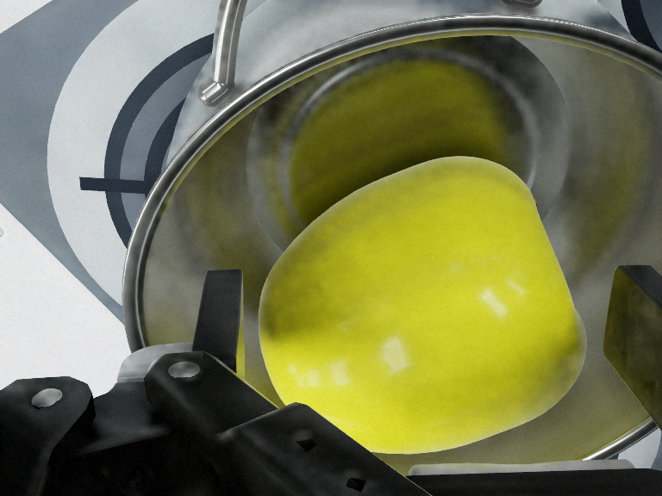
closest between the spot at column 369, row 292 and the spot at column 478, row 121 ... The spot at column 369, row 292.
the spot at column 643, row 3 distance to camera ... 6.8 inches.
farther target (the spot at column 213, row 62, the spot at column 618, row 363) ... The spot at column 618, row 363.
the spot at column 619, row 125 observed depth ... 7.3 inches.
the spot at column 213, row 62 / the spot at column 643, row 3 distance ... 3.9 inches.
